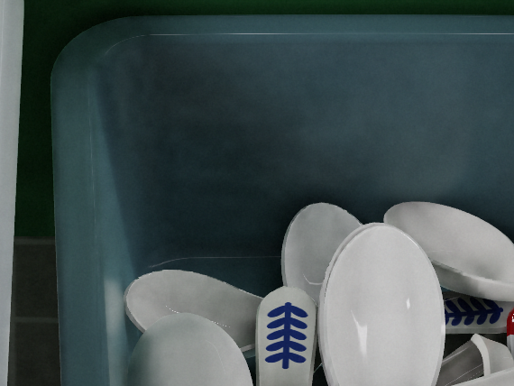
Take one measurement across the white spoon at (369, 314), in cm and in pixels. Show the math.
Actual size: about 3.9 cm
Edges: (323, 314), (444, 314)
Size in pixels = 444 - 323 = 121 px
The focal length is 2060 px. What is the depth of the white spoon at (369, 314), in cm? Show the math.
Depth = focal length * actual size / size in pixels = 2060 * 3.9 / 121 = 66.4 cm
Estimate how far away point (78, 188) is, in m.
0.650
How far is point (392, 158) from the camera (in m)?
0.739
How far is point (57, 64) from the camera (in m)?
0.688
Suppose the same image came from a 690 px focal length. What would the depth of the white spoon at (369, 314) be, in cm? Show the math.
Depth = focal length * actual size / size in pixels = 690 * 3.9 / 121 = 22.2 cm
